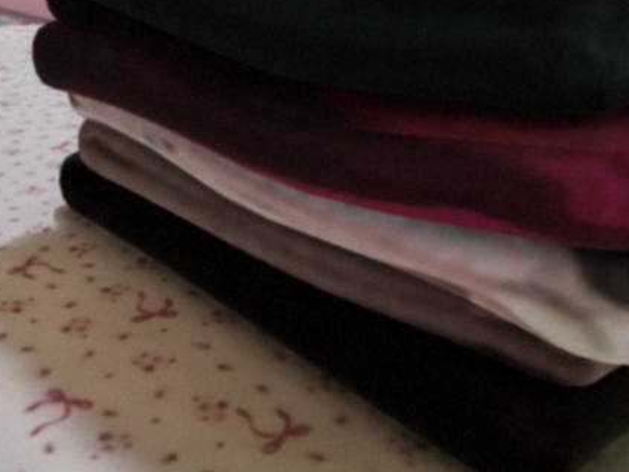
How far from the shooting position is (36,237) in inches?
17.86

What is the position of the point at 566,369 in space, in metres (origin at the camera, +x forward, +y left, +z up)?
(0.285, -0.079, -0.042)

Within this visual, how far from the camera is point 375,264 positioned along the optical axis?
319 mm

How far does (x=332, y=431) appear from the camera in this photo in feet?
1.069

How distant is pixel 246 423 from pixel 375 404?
52 millimetres

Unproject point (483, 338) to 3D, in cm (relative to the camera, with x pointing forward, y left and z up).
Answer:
(29.9, -5.6, -3.5)

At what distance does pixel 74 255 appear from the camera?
0.437 meters

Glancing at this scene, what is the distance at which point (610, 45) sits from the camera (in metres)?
0.243

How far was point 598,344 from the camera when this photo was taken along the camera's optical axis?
25.8 cm

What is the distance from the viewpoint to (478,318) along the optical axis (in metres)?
0.298

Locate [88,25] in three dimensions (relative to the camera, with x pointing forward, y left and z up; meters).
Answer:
(0.412, 0.123, 0.115)

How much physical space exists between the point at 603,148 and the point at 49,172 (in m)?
0.405

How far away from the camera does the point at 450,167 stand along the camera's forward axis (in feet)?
0.849

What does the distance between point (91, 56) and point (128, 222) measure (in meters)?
0.097

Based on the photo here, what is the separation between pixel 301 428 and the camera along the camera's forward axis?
12.82 inches
